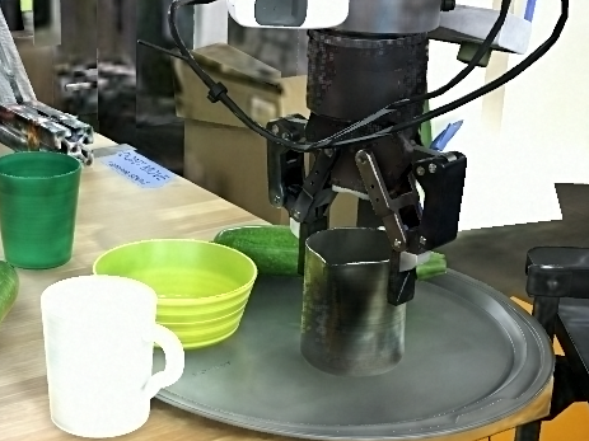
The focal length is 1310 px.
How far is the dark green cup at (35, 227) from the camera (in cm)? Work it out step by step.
Actual span ≈ 10.4 cm
Endpoints: (35, 151), (35, 269)
Apparent span = 269 - 151 = 118 px
Depth = focal length · actual span / apparent span = 1310 · 10.4 / 118 = 115.5 cm
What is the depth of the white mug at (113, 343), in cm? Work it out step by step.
Actual span ≈ 10.4 cm
Endpoints: (107, 276), (121, 434)
Apparent span = √((121 - 107)² + (434 - 276)²) = 159 px
Depth = focal length · actual span / apparent span = 1310 · 10.4 / 159 = 85.7 cm
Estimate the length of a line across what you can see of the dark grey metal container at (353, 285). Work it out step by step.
Actual span ≈ 10.5 cm
Endpoints: (353, 227), (353, 377)
Apparent span = 377 - 227 = 150 px
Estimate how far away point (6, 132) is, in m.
1.392
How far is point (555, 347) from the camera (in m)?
2.763
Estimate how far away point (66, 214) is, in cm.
106.7
